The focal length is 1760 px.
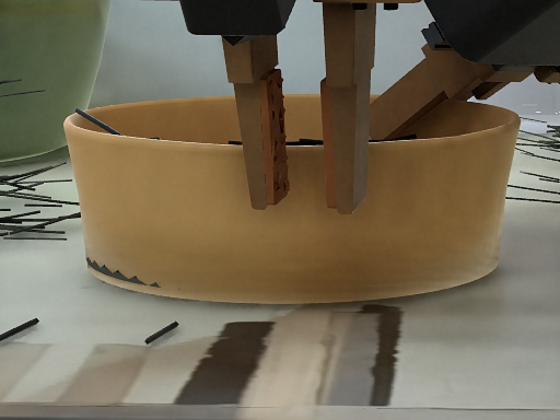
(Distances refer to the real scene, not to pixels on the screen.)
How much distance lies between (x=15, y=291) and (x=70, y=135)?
0.167ft

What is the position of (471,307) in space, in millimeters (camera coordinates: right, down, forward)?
(54, 28, 499)

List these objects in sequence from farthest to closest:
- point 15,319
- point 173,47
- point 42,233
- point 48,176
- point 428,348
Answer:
point 173,47 → point 48,176 → point 42,233 → point 15,319 → point 428,348

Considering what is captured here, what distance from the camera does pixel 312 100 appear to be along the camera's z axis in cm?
62.9

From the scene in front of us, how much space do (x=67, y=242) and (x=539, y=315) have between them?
18.8 cm

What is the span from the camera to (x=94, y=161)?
0.53 metres

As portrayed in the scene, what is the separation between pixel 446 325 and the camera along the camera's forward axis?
0.48m

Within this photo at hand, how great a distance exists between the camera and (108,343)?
0.46 m

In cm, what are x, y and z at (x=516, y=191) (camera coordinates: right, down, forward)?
(9.4, -0.7, 70.3)

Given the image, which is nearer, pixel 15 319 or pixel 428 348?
pixel 428 348

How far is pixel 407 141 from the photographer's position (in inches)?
19.60

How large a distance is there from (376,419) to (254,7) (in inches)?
3.84

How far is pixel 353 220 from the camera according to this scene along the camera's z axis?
0.50 meters

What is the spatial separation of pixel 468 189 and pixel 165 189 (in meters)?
0.09

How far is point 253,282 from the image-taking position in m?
0.50

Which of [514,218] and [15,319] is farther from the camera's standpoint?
[514,218]

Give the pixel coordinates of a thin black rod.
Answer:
(12, 331)

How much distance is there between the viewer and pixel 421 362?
43.9cm
